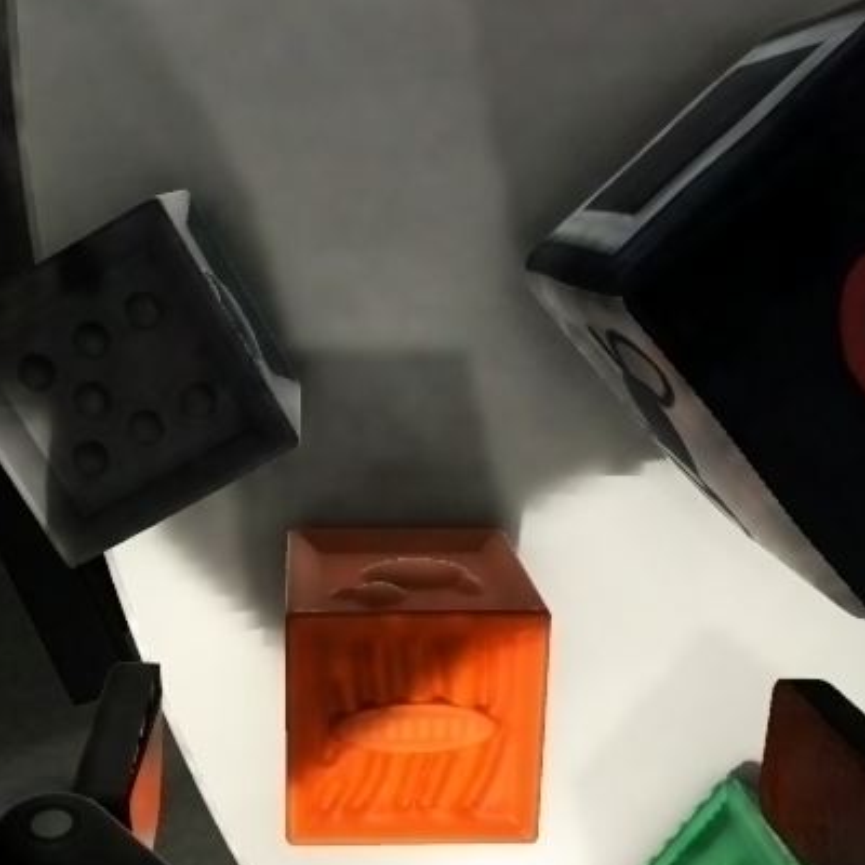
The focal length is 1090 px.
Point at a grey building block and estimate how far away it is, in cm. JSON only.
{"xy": [150, 407], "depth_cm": 21.3}
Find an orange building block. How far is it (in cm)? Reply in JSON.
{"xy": [448, 619], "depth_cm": 21.9}
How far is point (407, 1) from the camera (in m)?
0.241
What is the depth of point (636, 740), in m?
0.283
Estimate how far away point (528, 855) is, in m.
0.292
